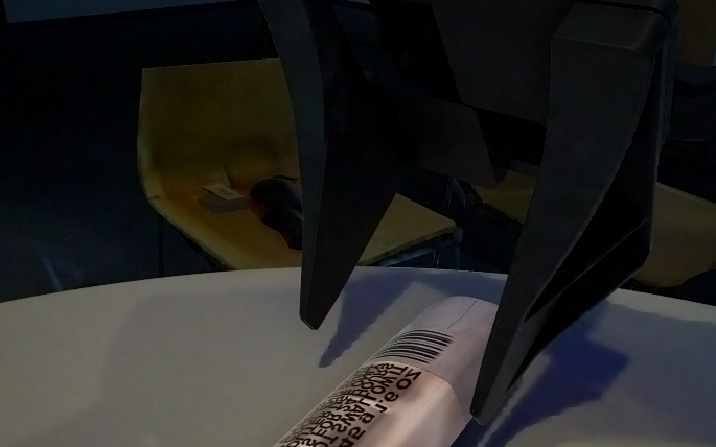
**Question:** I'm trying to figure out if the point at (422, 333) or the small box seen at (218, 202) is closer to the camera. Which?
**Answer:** the point at (422, 333)

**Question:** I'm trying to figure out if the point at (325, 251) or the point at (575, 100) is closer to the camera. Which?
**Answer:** the point at (575, 100)

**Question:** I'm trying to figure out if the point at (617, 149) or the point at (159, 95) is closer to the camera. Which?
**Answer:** the point at (617, 149)

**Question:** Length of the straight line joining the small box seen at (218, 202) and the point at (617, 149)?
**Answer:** 100.4 cm

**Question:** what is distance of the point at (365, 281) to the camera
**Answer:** 30.4 cm

